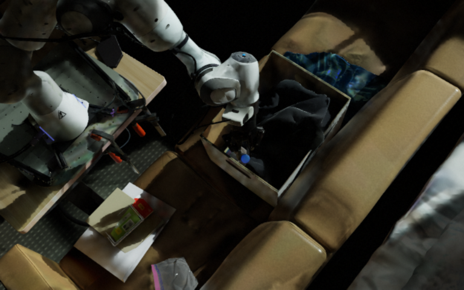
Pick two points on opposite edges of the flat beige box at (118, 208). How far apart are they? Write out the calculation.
True size ≈ 16.3 cm
Endpoints: (99, 233), (129, 195)
Size in pixels = √((129 - 99)² + (233 - 195)²) = 48 px
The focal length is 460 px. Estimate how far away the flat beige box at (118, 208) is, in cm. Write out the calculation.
Depth = focal length × true size / size in pixels = 460 × 16.3 / 48 = 156.2 cm
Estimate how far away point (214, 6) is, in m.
2.72
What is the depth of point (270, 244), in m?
1.13
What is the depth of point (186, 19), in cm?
270.7
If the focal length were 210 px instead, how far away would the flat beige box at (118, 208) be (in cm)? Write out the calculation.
Depth = focal length × true size / size in pixels = 210 × 16.3 / 48 = 71.3 cm
